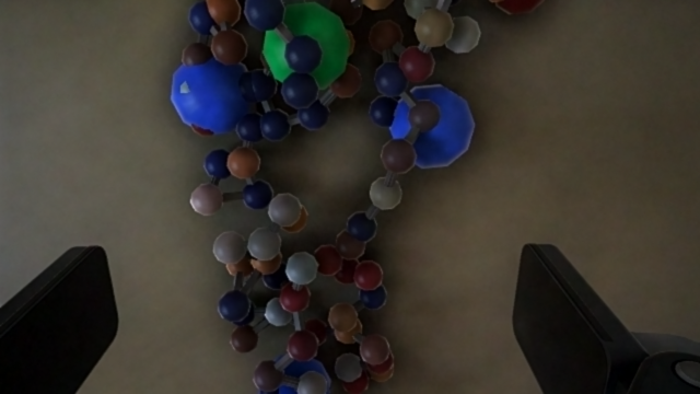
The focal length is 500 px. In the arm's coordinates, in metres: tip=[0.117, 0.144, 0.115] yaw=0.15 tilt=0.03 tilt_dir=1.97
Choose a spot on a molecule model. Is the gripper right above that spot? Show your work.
Molecule model: pixel (303, 34)
Spot straight below the gripper: (324, 211)
Gap right in the picture: about -0.003 m
Gap up in the picture: about 0.050 m
Picture right, in the arm's axes = (cos(yaw), sin(yaw)) = (cos(0.15), sin(0.15)) = (0.989, 0.149)
Picture up, in the arm's axes = (-sin(yaw), cos(yaw)) = (-0.149, 0.989)
Move = gap right * picture right + gap up * picture up = -0.003 * (0.989, 0.149) + 0.050 * (-0.149, 0.989) = (-0.010, 0.049) m
New position = tip + move = (0.117, 0.144) + (-0.010, 0.049) = (0.107, 0.193) m
Length of the move = sqrt((-0.010)^2 + 0.049^2) = 0.050 m
Lined up (within 0.02 m)? 0.050 >= 0.02, so no
